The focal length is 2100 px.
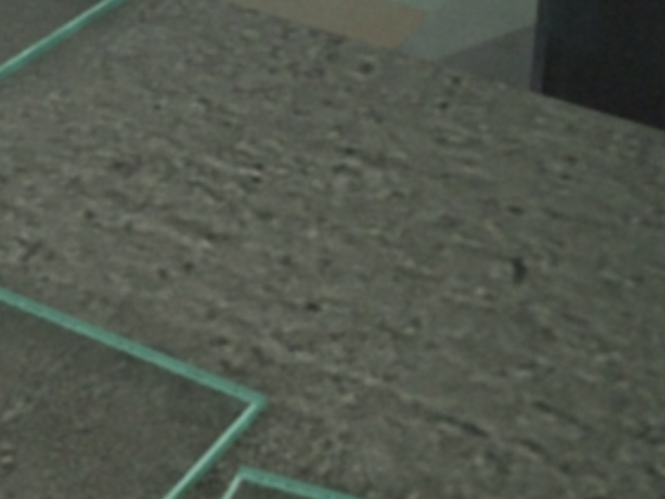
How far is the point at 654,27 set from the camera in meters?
0.91

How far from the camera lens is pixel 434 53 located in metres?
1.22

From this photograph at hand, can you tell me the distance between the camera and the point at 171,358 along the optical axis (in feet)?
1.54

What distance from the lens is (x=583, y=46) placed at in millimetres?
938

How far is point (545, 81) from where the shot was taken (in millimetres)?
959

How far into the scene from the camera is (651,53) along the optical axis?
0.92 meters

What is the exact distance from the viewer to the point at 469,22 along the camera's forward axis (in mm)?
1245
